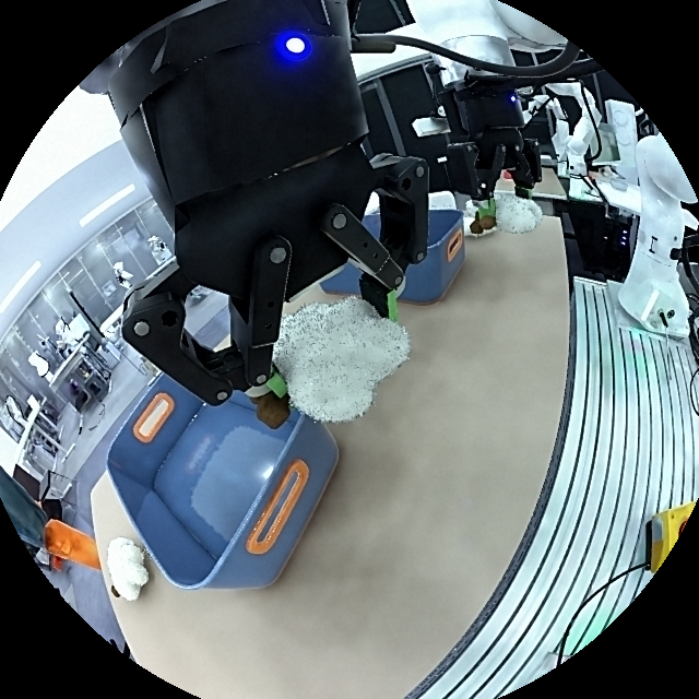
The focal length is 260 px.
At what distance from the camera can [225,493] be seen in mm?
238

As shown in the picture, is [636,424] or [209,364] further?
[636,424]

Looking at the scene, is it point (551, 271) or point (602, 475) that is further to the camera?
point (551, 271)

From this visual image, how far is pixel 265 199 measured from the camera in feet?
0.229

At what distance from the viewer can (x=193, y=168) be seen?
41 millimetres

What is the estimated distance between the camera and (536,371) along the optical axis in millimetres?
238

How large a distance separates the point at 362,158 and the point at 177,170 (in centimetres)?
6.7

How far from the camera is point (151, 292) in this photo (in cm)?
6.7

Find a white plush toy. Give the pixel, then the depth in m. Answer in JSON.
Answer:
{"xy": [336, 339], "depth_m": 0.129}

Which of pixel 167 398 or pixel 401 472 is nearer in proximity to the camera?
pixel 401 472

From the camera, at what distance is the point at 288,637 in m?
0.120

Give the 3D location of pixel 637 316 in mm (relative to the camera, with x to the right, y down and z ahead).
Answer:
(618, -72, 311)

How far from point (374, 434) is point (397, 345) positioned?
160 millimetres

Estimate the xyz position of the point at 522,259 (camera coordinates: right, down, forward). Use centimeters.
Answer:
(32.4, -16.9, 39.6)

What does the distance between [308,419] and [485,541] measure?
17.4 cm

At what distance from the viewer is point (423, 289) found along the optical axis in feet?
1.191

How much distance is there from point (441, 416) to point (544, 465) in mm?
116

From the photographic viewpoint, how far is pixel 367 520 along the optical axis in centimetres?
19.5
